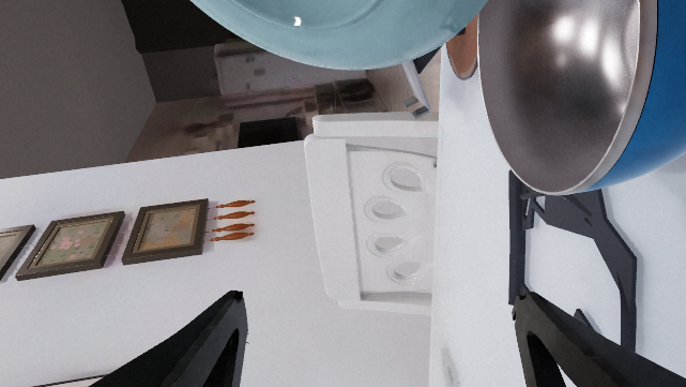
Work out how far the white chair located at <344, 235> is from the camera's viewpoint. Give it in cm.
From the viewpoint of this photo, the white chair located at <344, 235> is 77.8cm away.
Can you tell how far the spot at pixel <348, 241> is from the camera? Give it in cm.
The spot at pixel <348, 241> has a depth from the camera of 78.4cm.
depth check: the spot at pixel <529, 303> vs the spot at pixel <561, 179>, which is farther
Comparing the spot at pixel <561, 179> and the spot at pixel <529, 303>, the more distant object is the spot at pixel <561, 179>.
Of the spot at pixel <314, 53> and the spot at pixel <57, 253>, which sits deeper in the scene?
Measured from the camera, the farther of the spot at pixel <314, 53> and the spot at pixel <57, 253> is the spot at pixel <57, 253>.
Tell me if the spot at pixel <505, 54> is beyond 10cm from the camera.
Yes.
Is the spot at pixel <363, 61> in excess of 10cm from the lens?
Yes.
